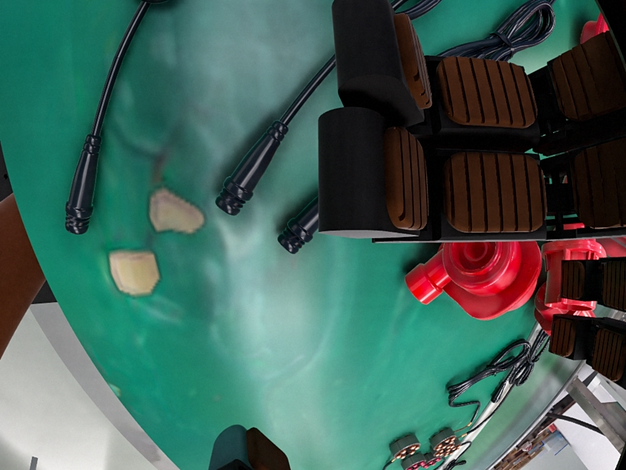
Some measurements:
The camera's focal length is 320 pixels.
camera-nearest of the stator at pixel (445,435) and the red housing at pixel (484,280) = The red housing
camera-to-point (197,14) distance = 9.1 cm
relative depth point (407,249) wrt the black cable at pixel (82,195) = 7.1 cm
